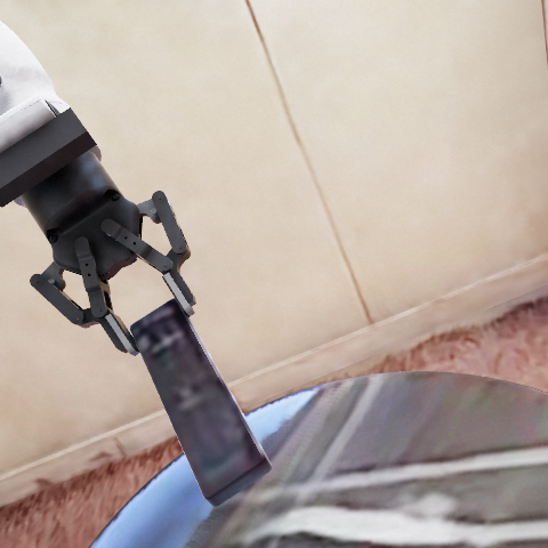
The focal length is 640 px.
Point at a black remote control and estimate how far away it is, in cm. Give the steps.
Pixel: (198, 409)
Opposite edges: (167, 417), (227, 384)
Span in pixels = √((227 − 167)² + (417 − 384)²) = 68 px
Real span ≈ 4.9 cm
Distance from the camera = focal length × real span / span in pixels = 640 × 4.9 / 68 = 46.1 cm
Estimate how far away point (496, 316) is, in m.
1.271
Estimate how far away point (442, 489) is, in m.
0.451
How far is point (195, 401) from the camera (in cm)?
47.1
